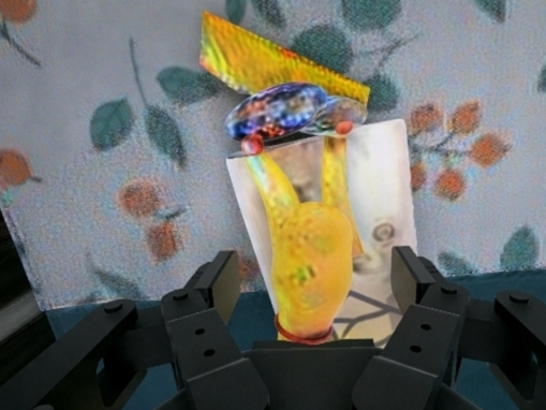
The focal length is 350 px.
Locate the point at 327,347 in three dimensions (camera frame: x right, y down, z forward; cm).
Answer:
(1.4, 3.6, 8.5)

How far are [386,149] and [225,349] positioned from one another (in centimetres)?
11.4

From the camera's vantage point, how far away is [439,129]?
0.19 metres

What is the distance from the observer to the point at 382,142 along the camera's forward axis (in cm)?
15.3

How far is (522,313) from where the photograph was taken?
3.42 inches

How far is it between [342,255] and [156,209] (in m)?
0.13

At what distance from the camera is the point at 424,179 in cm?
19.9

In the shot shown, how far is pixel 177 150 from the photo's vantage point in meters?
0.21

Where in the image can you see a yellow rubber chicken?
(318, 236)

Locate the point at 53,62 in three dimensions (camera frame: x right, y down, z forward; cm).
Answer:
(-12.1, -7.9, 20.8)

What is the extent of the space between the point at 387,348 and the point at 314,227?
2.90 inches

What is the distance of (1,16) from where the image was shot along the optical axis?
0.672 ft

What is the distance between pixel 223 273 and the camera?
134mm

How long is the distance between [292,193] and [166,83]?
0.10m

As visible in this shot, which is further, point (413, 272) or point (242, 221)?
point (242, 221)

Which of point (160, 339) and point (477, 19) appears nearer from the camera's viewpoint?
point (160, 339)

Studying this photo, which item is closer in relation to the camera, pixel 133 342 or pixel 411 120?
pixel 133 342

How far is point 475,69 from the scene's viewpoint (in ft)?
0.59
